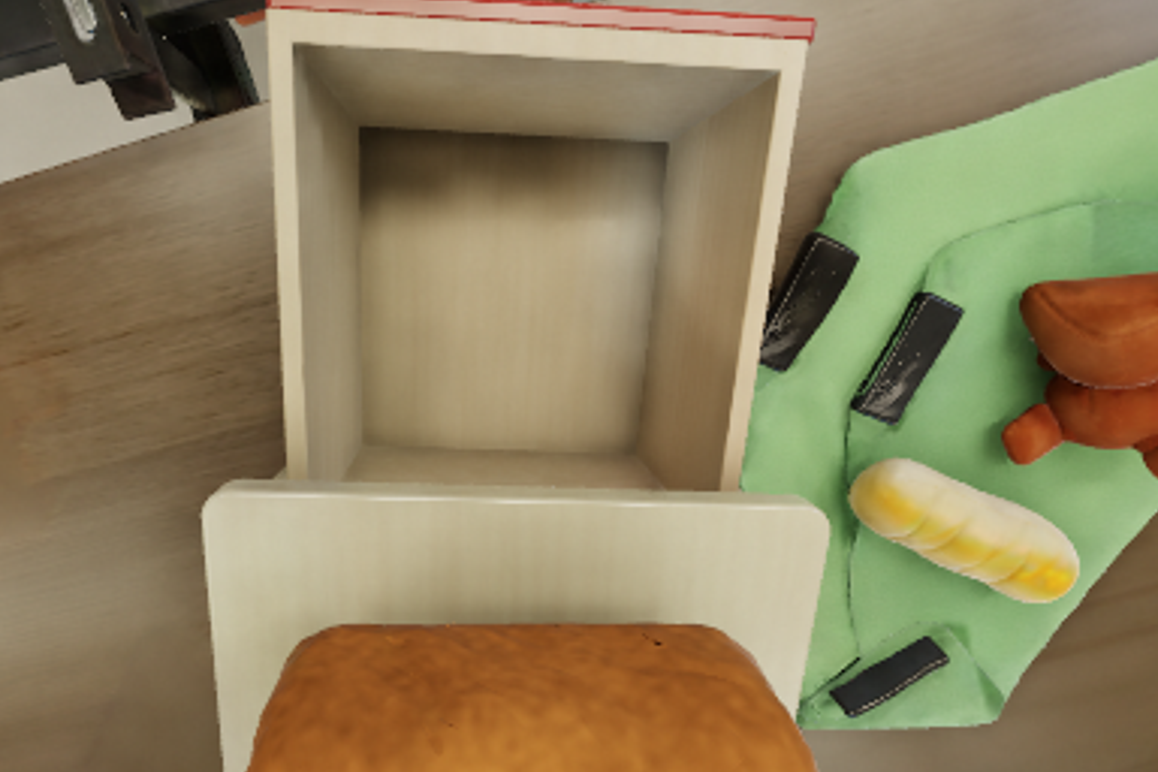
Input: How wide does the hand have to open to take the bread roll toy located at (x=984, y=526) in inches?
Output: 1.3
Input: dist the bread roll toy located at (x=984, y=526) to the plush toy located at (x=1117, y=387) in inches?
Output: 2.4
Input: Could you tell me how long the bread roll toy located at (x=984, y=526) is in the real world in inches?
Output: 3.7
